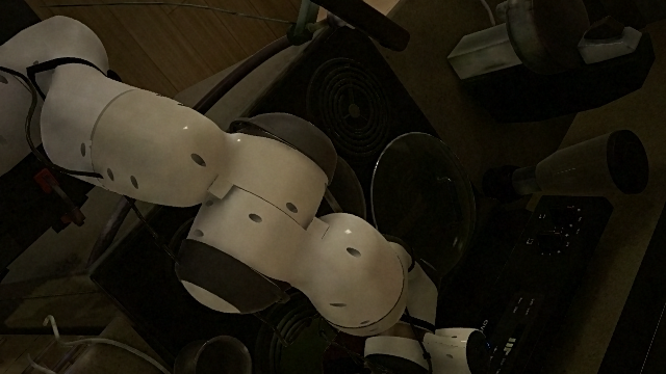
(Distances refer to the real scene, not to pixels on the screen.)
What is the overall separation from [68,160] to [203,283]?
19.0 centimetres

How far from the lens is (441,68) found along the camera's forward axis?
176.5cm

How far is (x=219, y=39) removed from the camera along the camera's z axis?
247.6cm

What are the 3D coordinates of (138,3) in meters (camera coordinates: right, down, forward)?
(-0.296, -0.280, 1.139)

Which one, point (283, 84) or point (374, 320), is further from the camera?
point (283, 84)

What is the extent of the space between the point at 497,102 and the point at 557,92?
6.10 inches

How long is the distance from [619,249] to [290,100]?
2.448 ft

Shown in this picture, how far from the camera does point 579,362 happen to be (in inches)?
54.00

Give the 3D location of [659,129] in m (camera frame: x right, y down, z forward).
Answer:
(0.786, -0.139, 1.799)

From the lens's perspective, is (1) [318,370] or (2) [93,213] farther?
(2) [93,213]

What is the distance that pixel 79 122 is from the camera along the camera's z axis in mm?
732

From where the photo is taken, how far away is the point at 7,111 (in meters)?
0.801

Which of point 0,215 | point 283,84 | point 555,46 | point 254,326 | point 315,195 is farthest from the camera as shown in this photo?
point 555,46

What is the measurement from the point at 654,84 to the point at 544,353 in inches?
38.84

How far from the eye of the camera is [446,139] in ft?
5.704

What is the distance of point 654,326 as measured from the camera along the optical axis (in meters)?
0.782

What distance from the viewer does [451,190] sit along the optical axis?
1.515m
